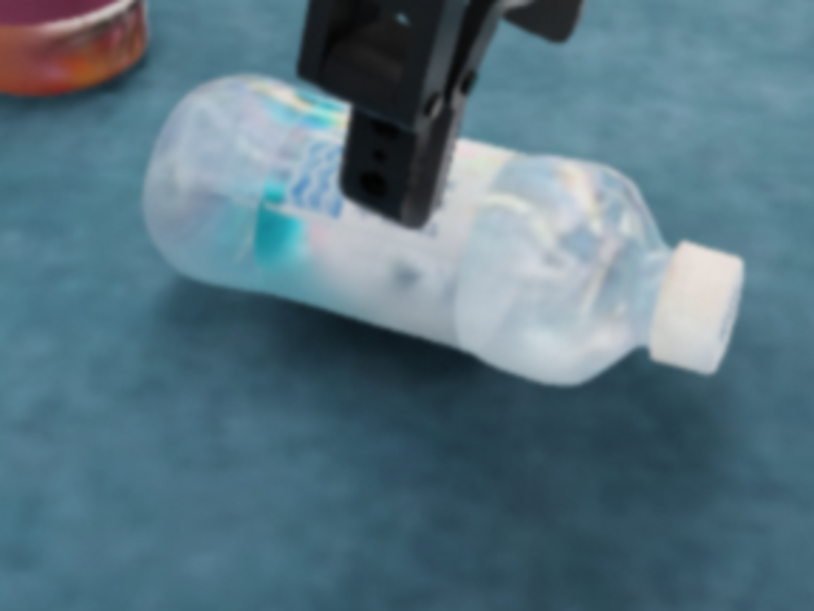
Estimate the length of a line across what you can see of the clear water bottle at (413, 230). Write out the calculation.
Actual span ~ 13.8 cm
Opposite edges: (150, 158), (658, 297)
Apparent span = sqrt((658 - 150)**2 + (297 - 158)**2) = 527 px
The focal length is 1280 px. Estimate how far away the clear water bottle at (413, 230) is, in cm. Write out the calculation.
Depth = focal length * actual span / apparent span = 1280 * 13.8 / 527 = 33.5 cm
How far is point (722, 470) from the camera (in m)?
0.32
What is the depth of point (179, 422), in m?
0.33
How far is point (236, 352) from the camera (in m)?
0.35
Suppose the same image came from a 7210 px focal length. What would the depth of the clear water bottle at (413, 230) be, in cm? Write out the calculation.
Depth = focal length * actual span / apparent span = 7210 * 13.8 / 527 = 188.8 cm
